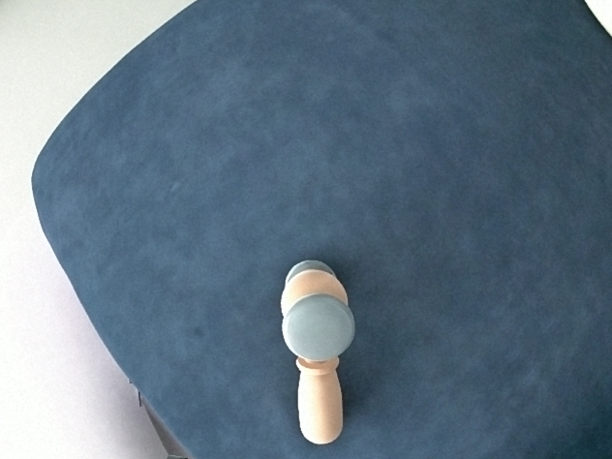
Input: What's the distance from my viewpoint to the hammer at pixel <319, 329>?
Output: Around 0.134 m
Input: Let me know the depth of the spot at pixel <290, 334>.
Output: Around 0.135 m
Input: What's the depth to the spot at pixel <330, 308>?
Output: Around 0.134 m
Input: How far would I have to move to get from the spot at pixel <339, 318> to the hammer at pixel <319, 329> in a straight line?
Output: Around 0.010 m
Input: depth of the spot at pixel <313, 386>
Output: Around 0.167 m
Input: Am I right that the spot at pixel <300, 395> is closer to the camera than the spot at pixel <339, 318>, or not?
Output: No
